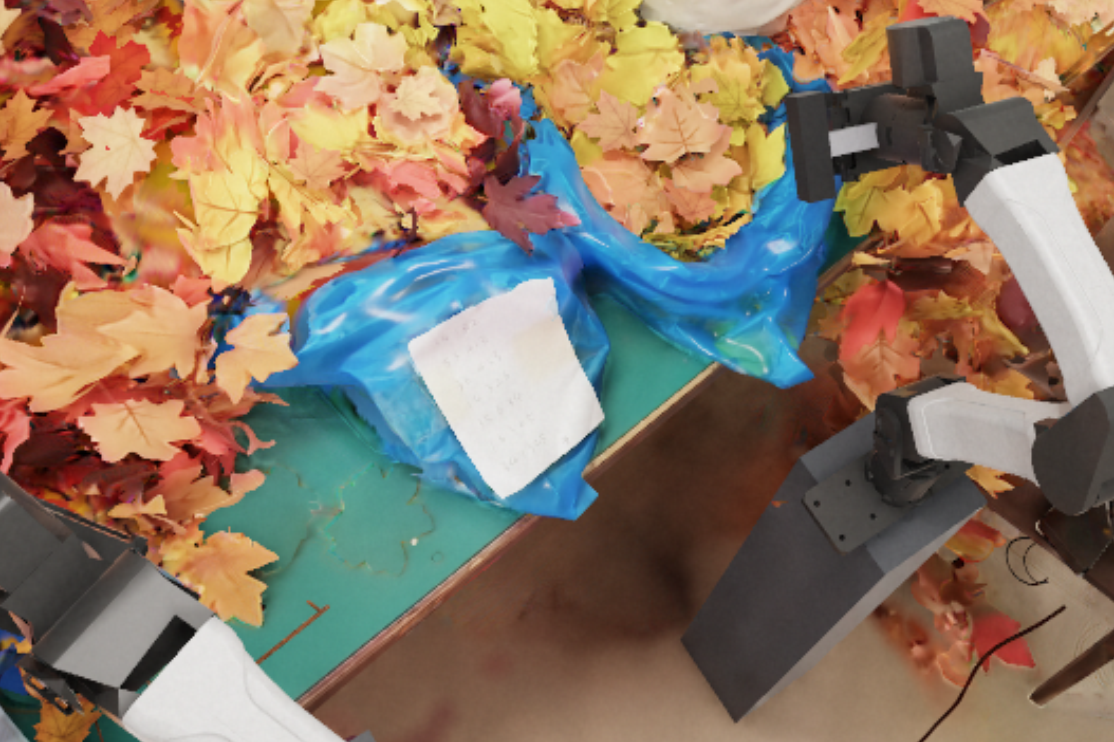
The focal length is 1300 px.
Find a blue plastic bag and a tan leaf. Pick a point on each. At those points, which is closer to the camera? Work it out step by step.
Blue plastic bag: at (726, 301), depth: about 130.1 cm
Tan leaf: at (132, 425), depth: about 110.9 cm
Compare the depths: 110.9 < 130.1
Closer to the camera: tan leaf
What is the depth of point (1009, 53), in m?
1.491
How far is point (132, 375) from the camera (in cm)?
112.0
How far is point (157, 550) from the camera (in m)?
1.124
